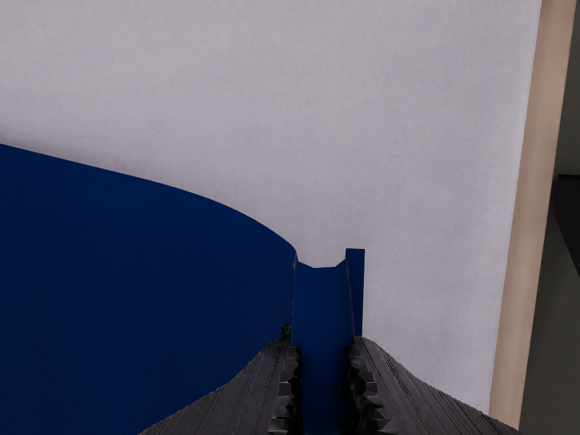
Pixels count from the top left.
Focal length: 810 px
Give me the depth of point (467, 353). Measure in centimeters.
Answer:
Somewhere near 22.4 centimeters.
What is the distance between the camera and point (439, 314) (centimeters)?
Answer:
Looks like 22.0 centimeters.
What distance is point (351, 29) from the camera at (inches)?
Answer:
Its depth is about 7.6 inches.
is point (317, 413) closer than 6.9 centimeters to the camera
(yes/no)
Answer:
No.
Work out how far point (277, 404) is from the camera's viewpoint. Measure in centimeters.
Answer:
It's roughly 9.2 centimeters from the lens.
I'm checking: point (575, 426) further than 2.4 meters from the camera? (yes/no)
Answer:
No.
